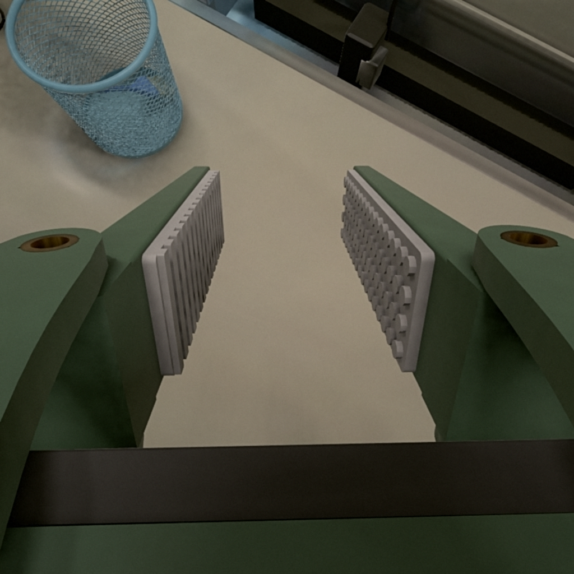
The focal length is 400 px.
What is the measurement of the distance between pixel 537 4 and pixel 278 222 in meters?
0.278

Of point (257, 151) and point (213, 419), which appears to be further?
point (257, 151)

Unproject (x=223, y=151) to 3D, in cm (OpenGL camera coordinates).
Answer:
(-5.2, 11.2, -33.6)

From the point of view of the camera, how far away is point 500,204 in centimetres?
33.3

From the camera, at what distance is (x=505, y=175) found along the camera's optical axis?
13.18 inches

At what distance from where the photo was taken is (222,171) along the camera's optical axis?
0.333m

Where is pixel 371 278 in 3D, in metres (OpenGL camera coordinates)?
(0.018, 0.002, -0.085)

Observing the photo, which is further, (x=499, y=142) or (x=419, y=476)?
(x=499, y=142)

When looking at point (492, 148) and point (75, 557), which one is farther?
point (492, 148)

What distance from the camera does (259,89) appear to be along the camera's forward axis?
346mm

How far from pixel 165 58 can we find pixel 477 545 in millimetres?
324

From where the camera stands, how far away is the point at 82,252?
0.044 metres

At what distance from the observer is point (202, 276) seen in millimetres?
88

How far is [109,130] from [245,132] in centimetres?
10.7

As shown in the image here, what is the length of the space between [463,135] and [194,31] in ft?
0.961

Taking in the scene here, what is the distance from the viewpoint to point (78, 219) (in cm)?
32.3

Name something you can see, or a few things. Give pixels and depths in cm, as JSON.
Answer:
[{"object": "black power adapter", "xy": [360, 53], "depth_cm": 36.7}, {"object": "blue mesh container", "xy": [114, 122], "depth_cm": 27.8}]

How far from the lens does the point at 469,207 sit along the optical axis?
1.088ft
